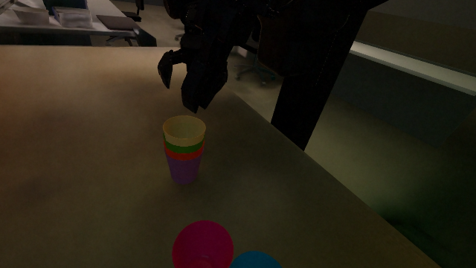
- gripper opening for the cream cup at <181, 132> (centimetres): 8
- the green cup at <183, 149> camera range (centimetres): 36
